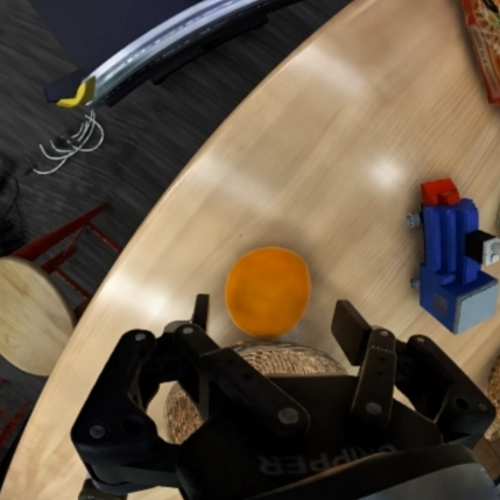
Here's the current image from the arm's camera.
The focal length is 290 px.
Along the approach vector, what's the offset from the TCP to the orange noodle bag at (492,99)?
3.9 cm
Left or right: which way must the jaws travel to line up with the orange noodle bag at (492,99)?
right
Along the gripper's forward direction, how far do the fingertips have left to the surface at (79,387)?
4.7 cm
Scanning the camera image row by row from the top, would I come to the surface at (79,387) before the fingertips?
no
